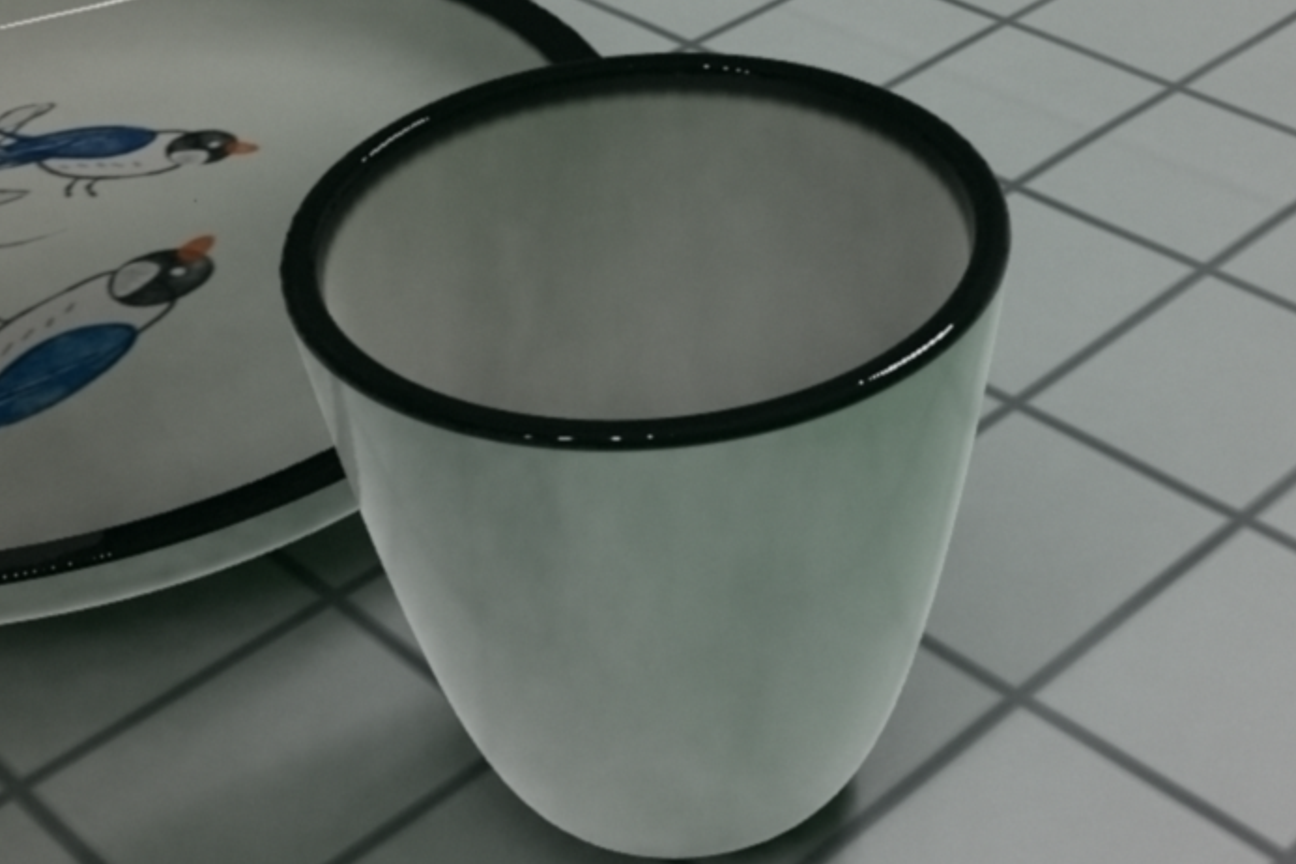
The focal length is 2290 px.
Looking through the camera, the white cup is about 8.3 inches away.
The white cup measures 2.6 inches across.
